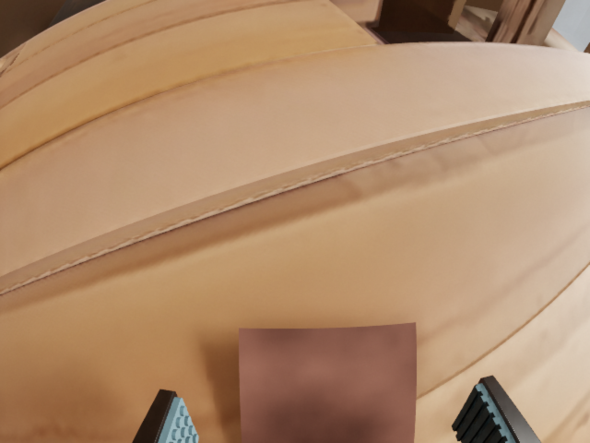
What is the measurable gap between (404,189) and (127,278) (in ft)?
0.447

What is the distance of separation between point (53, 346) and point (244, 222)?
0.373ft

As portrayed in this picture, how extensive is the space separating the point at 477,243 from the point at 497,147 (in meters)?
0.075

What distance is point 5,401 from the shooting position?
86mm

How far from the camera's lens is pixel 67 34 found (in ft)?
0.847

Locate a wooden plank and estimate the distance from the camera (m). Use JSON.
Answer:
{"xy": [67, 53], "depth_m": 0.228}

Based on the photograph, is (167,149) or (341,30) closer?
(167,149)

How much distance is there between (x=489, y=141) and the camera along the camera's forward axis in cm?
15.8

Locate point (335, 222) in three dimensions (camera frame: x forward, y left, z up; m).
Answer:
(0.133, -0.018, -0.001)

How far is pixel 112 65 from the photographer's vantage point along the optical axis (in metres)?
0.204

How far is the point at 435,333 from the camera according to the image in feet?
0.358

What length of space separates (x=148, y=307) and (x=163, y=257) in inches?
0.91

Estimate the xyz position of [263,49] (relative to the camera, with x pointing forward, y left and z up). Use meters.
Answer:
(0.199, 0.024, 0.127)

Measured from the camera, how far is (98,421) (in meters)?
0.090

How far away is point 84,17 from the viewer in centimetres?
28.0

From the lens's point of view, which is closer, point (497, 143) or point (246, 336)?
point (246, 336)

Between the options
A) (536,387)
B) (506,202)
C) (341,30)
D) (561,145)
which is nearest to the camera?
(536,387)

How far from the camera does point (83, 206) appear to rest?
13.8 centimetres
